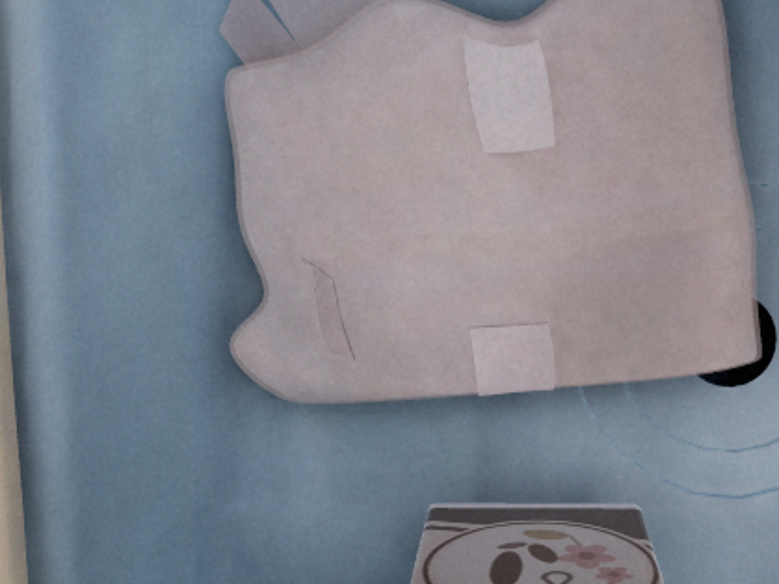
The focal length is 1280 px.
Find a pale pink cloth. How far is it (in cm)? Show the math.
Location: (547, 257)
Edges: (234, 163), (739, 148)
Apparent size = sqrt((739 - 234)**2 + (163 - 148)**2) = 505 px
Real size ~ 9.0 cm
Distance from the camera = focal length * real size / apparent size = 1280 * 9.0 / 505 = 22.8 cm
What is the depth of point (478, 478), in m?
0.248
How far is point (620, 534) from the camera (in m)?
0.211
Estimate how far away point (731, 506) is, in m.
0.248
